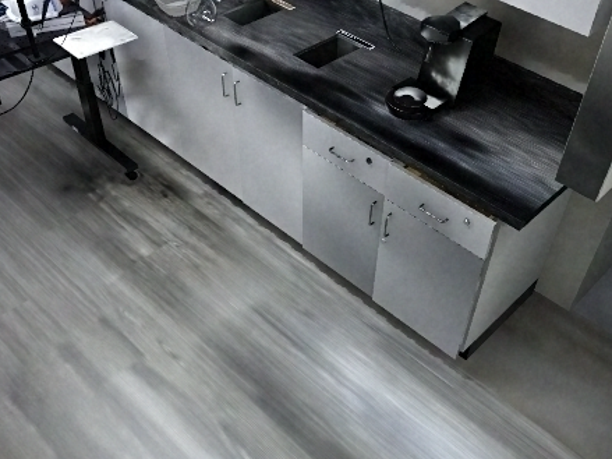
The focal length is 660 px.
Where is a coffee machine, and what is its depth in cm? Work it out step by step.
Position in the image: (460, 38)
Edges: (421, 119), (476, 5)
Size in pixels = √((476 − 421)² + (119 − 5)²) = 127 px
True size ≈ 45.6 cm
Distance from the camera = focal length × true size / size in pixels = 660 × 45.6 / 127 = 237.0 cm
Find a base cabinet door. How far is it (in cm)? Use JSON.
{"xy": [202, 96], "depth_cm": 286.0}
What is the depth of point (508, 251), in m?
2.293
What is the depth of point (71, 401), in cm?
242.9
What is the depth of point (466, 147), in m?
2.213
